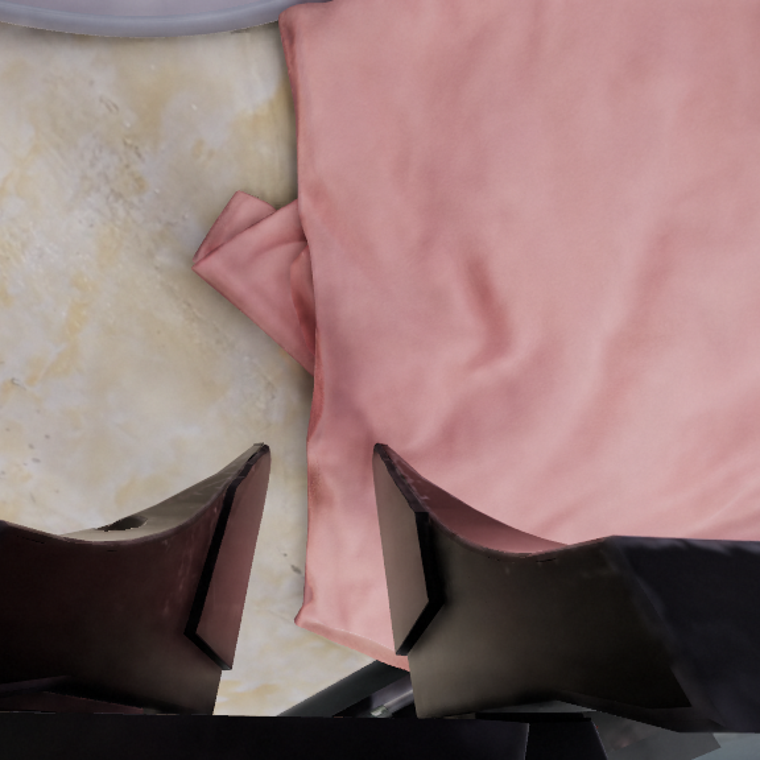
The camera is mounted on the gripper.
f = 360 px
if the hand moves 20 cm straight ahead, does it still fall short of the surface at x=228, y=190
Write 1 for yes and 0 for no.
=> 0
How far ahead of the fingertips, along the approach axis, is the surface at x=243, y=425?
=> 2.5 cm
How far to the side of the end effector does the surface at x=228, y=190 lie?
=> 3.6 cm left
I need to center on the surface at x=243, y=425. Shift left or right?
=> Left
